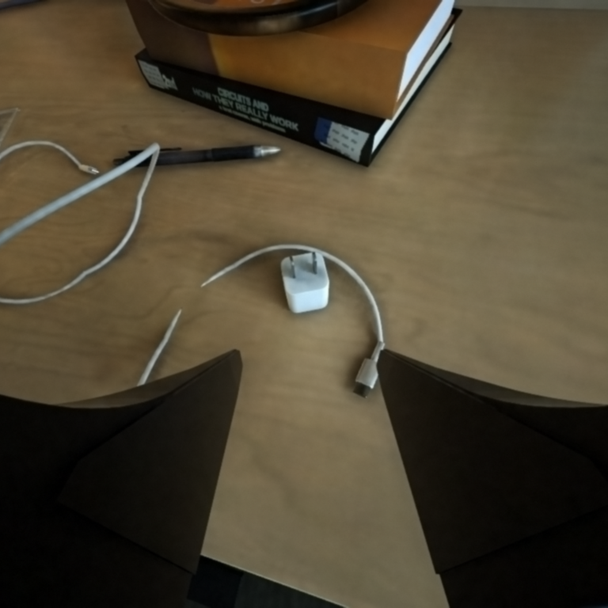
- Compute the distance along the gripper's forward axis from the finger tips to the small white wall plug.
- Approx. 5.1 cm.
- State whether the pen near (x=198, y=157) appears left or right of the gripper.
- Left.
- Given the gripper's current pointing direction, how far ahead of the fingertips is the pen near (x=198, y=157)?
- Approx. 19.2 cm.
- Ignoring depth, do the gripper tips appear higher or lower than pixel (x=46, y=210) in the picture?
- Lower.
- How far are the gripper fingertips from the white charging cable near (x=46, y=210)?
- Approx. 11.7 cm.
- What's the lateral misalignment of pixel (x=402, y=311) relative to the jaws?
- Right by 6.1 cm.
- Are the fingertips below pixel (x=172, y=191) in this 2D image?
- Yes.
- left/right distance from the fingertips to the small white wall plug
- Left by 0.2 cm.
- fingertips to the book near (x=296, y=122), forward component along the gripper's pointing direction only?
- Approx. 20.3 cm.
